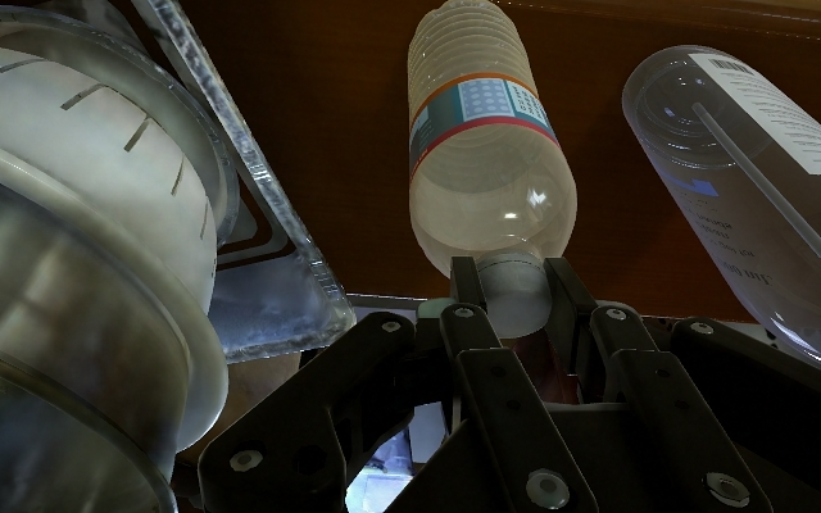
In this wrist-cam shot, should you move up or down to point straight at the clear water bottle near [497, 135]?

up

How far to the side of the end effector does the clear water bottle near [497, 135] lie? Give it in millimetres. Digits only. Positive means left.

2

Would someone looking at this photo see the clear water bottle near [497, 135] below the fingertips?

no

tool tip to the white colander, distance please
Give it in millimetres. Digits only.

168

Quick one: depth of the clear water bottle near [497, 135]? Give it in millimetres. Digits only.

175

